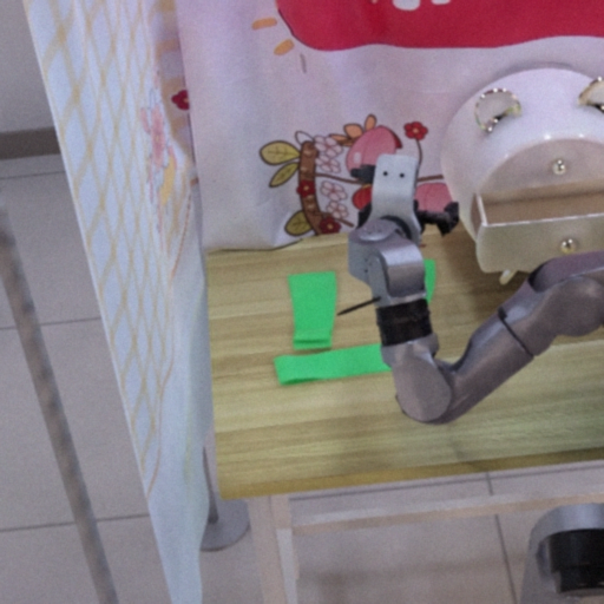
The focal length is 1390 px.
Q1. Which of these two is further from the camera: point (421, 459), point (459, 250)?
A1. point (459, 250)

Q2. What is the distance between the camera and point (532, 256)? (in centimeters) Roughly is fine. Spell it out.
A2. one hundred eighty-two centimetres

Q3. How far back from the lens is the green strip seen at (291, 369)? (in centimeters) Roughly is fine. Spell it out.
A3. one hundred eighty-five centimetres

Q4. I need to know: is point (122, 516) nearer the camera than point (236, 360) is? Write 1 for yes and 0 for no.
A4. 0

